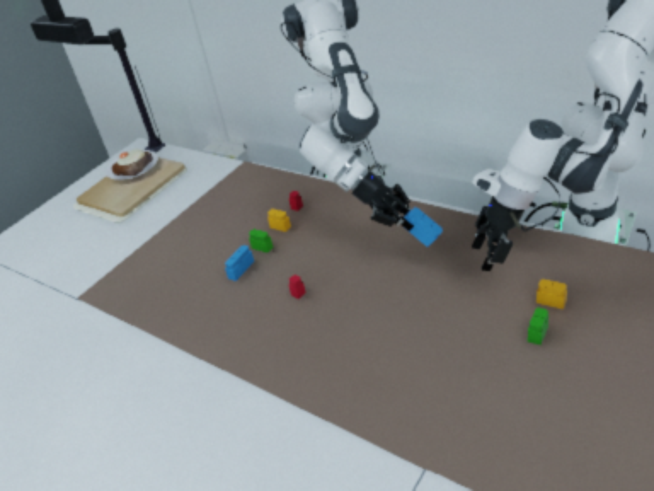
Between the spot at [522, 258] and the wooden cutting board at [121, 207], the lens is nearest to the spot at [522, 258].
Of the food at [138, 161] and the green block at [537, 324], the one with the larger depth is the food.
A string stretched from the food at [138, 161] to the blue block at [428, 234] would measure 1.19m.
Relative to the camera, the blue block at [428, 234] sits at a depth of 1.60m.
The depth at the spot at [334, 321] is 1.62m.
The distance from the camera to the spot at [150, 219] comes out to 2.12m.
